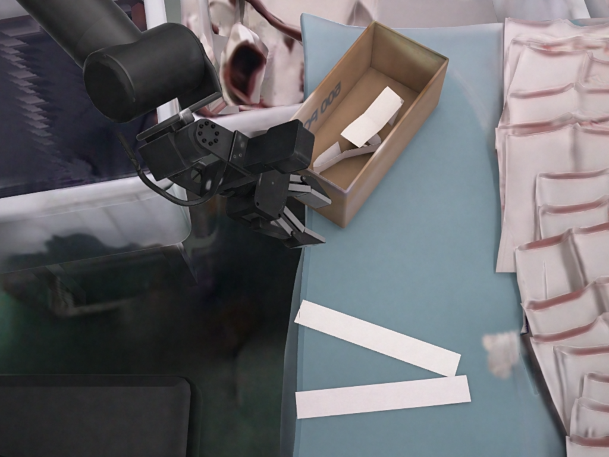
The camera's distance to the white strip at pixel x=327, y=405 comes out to 944 mm.
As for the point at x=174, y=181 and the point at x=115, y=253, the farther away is the point at x=115, y=253.
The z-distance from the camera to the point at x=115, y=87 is 714 mm.
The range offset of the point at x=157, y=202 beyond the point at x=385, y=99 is 201 mm.
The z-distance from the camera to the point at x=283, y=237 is 855 mm.
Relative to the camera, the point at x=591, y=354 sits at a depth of 903 mm.
